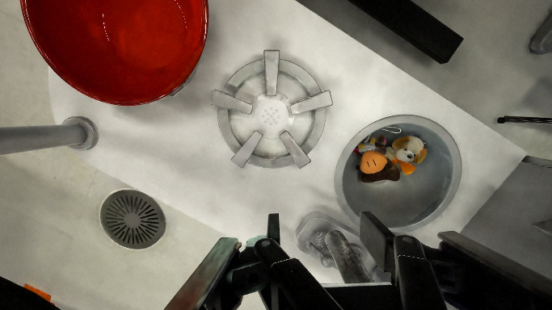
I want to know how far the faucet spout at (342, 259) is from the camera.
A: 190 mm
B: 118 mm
A

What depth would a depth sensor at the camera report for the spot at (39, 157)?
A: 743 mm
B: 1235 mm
A

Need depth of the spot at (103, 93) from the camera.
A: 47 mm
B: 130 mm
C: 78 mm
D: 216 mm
D

